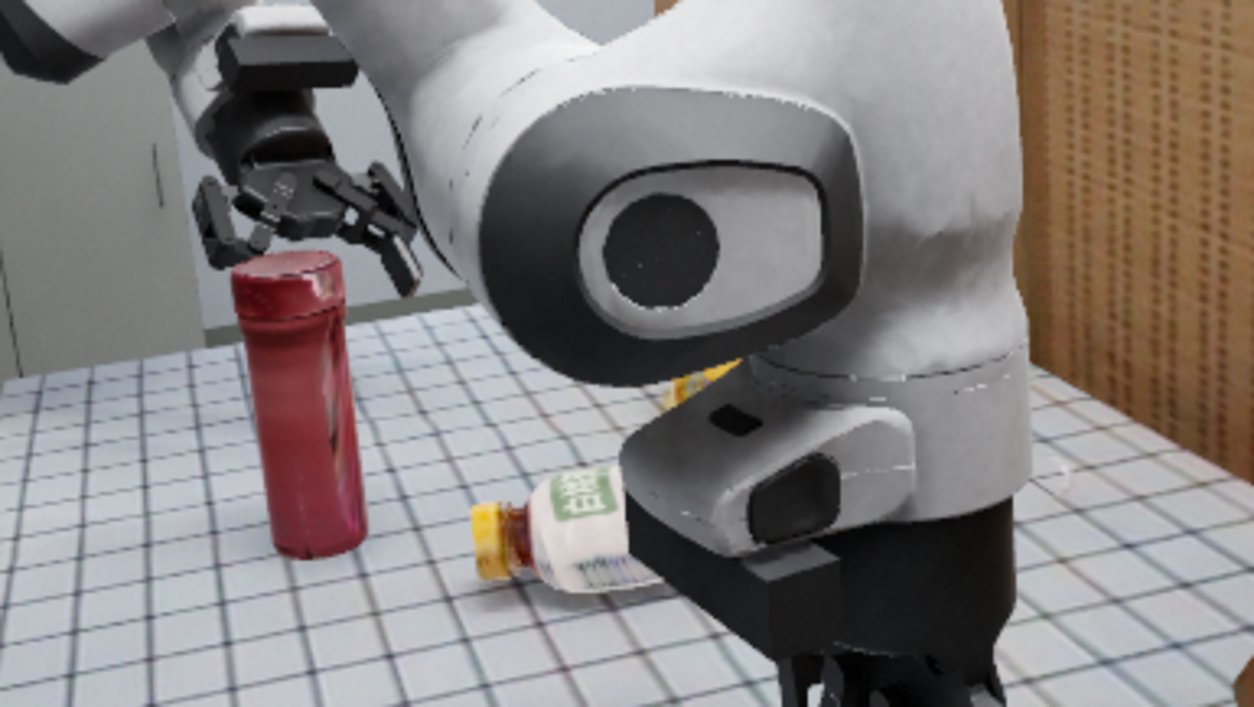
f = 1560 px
The dark red thermos near (x=314, y=353) less wide than 13 cm?
yep
How much does the dark red thermos near (x=314, y=353) measure along its longest side (centimetres)? Just the number.
14.3
